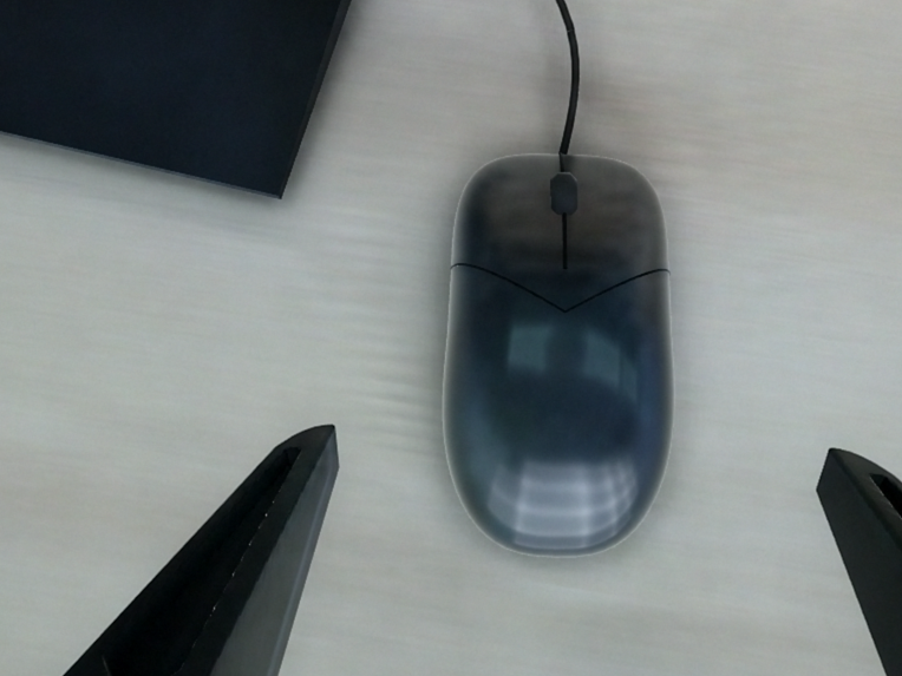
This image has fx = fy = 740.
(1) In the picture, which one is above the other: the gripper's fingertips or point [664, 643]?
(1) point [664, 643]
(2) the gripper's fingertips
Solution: 2
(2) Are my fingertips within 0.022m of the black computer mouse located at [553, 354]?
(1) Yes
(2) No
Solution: 2
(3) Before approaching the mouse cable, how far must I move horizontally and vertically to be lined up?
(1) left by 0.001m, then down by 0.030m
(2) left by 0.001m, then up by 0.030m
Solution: 2
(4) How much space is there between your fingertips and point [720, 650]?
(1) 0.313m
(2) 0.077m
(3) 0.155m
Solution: 2
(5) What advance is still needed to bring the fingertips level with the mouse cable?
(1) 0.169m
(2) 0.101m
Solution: 2
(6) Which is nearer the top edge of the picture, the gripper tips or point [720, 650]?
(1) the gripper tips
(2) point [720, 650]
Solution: 1
